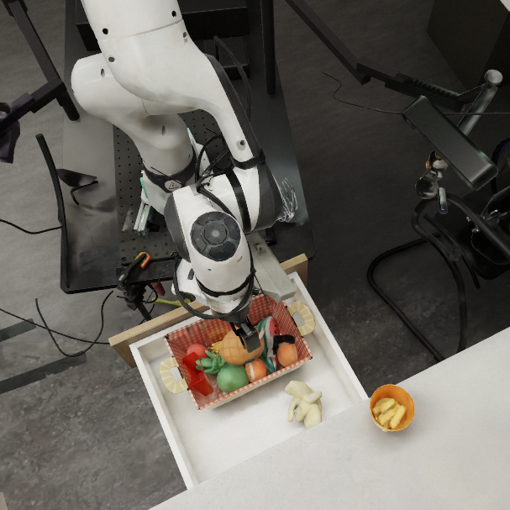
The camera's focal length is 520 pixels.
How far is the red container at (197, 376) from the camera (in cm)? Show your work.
True size ≈ 9.6 cm
Edge pixels: (187, 355), (207, 395)
Size in pixels = √((207 − 187)² + (395 − 355)²) = 45 px
Distance from the camera = focal length × true size ÷ size in pixels = 520 × 9.6 ÷ 45 = 110.9 cm
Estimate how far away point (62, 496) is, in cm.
172.4
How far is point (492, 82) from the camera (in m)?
0.90
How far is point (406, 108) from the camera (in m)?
0.78
